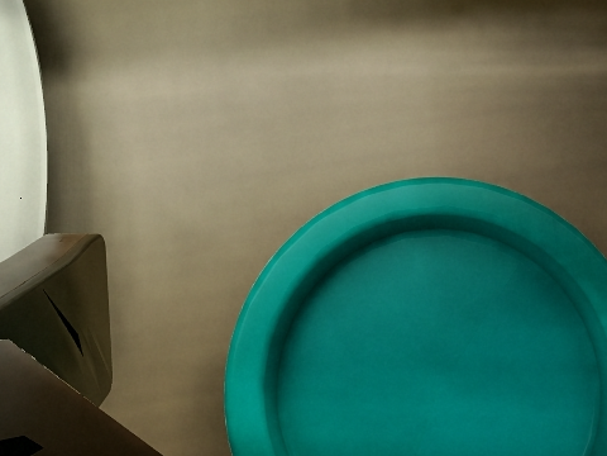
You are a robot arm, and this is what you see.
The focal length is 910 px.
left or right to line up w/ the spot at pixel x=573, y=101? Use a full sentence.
The spot at pixel x=573, y=101 lies to the gripper's right.

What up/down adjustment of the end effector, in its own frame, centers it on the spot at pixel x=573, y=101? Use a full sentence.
Move the gripper 0.023 m up.

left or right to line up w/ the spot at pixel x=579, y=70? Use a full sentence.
The spot at pixel x=579, y=70 lies to the gripper's right.

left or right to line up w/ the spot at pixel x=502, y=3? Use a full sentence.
The spot at pixel x=502, y=3 lies to the gripper's right.

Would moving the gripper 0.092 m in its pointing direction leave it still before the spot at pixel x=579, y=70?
No.

